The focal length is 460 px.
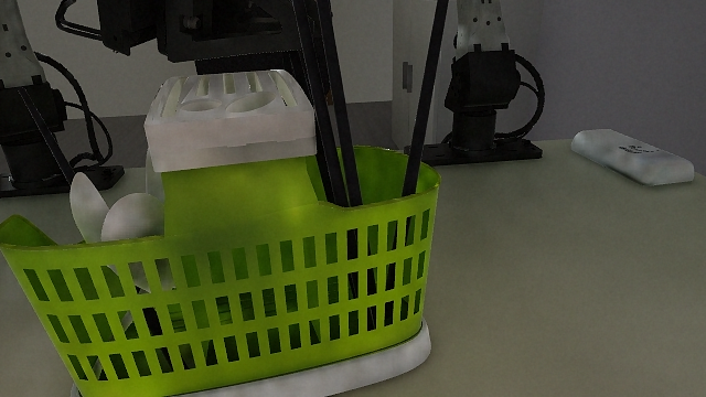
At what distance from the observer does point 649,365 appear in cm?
31.7

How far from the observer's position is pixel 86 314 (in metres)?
0.241

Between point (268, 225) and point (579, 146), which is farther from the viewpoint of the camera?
point (579, 146)

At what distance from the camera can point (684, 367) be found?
12.36 inches

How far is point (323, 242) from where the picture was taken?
253mm

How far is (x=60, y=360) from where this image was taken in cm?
33.7

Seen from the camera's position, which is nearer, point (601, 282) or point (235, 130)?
point (235, 130)

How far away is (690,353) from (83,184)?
15.93 inches

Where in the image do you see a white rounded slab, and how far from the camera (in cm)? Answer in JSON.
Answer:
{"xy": [649, 173], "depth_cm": 57.9}

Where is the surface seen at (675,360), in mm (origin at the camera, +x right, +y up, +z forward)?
(224, -112, 321)

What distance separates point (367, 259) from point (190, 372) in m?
0.125

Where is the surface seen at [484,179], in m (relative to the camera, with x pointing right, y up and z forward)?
(0.178, 0.026, 0.622)

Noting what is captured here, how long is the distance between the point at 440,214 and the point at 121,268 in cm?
37.1

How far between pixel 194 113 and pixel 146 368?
0.595ft

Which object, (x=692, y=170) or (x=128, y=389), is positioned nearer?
(x=128, y=389)

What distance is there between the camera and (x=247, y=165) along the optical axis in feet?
0.736

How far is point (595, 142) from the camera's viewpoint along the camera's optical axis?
67.1 cm

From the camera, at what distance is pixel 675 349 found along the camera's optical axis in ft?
1.083
